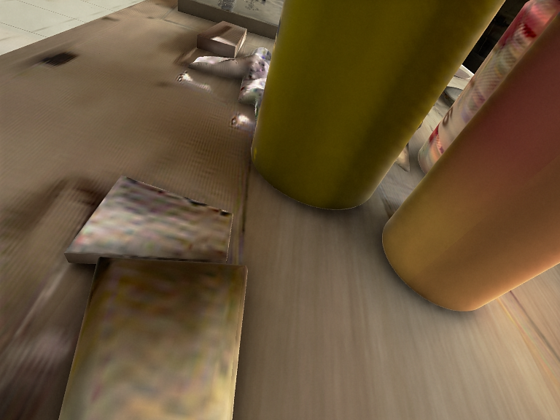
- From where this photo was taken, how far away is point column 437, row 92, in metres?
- 0.129m.
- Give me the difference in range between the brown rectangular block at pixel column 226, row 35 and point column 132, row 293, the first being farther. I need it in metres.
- 0.224m.
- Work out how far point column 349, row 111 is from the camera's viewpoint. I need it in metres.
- 0.125m.
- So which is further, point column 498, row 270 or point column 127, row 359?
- Point column 498, row 270.
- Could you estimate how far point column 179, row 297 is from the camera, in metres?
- 0.091m.
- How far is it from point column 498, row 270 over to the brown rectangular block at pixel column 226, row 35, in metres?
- 0.334m.
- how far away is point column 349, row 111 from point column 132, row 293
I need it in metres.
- 0.113m.
